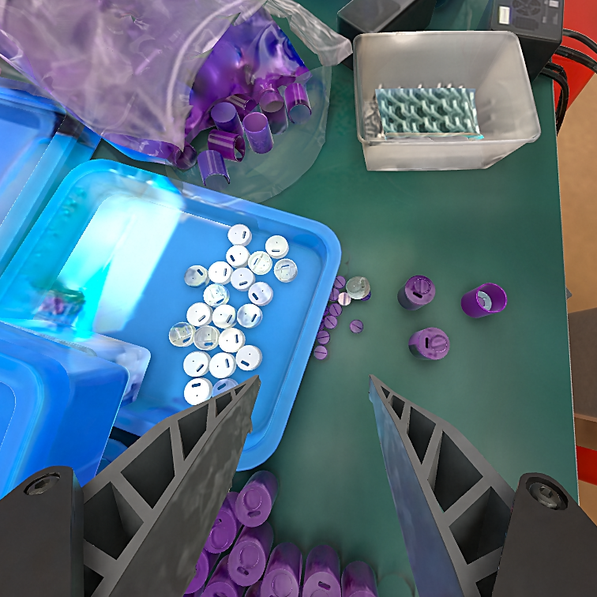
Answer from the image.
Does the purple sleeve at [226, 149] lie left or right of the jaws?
left

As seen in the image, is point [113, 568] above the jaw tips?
no

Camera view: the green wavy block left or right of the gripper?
right

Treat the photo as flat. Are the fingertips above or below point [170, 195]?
below

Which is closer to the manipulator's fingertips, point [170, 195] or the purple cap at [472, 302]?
the purple cap at [472, 302]

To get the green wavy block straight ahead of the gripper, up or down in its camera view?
up

